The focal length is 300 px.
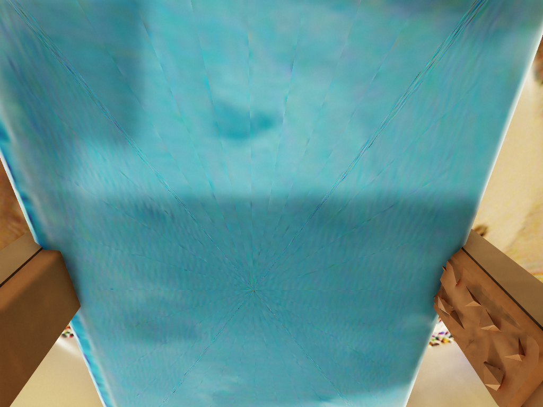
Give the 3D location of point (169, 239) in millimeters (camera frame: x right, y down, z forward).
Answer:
(-16, 6, 47)

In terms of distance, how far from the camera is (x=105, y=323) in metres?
0.06

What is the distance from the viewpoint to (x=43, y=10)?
0.109 feet

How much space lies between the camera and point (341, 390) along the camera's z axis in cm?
6.6

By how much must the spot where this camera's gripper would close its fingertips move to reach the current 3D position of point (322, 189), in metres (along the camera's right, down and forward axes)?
(0.010, -0.008, -0.023)

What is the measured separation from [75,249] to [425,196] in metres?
0.05

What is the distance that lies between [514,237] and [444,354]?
4.8 cm

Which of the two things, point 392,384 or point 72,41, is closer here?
point 72,41

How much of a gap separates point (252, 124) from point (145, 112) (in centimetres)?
1.4

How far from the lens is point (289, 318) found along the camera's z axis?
0.182 feet

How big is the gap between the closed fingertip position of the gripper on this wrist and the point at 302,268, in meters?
0.02

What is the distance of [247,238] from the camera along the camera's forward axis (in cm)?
4.7

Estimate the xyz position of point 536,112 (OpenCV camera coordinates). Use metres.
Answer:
(0.068, -0.023, 0.077)

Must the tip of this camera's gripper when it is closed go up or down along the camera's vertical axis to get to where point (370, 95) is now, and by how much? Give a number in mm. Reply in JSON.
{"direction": "up", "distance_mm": 19}

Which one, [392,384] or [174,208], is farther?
[392,384]

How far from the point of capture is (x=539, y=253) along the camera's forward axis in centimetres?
9.0

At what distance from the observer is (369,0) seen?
33mm

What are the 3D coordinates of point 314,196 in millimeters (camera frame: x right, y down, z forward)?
(6, -1, 44)

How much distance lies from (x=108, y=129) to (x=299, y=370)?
57mm

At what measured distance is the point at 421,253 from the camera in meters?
0.05

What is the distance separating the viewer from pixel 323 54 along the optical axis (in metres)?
0.04

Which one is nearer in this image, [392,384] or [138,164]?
[138,164]

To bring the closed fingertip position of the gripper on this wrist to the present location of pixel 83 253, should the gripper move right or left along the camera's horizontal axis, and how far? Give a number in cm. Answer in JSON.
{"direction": "left", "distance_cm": 2.7}

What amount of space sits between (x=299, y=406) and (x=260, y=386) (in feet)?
0.04
